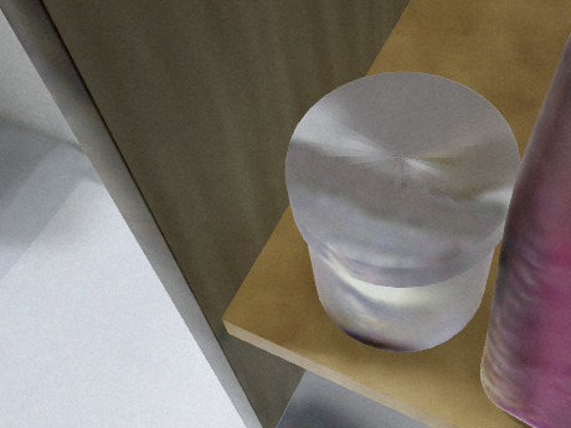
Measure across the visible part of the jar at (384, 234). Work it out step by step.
Actual size ≈ 9.8 cm
Endpoints: (358, 341), (424, 73)
Size in the image = √((424 − 358)² + (341 − 73)²) = 276 px
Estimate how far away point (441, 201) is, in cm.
22.1
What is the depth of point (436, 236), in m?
0.215
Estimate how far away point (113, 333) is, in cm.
92.8
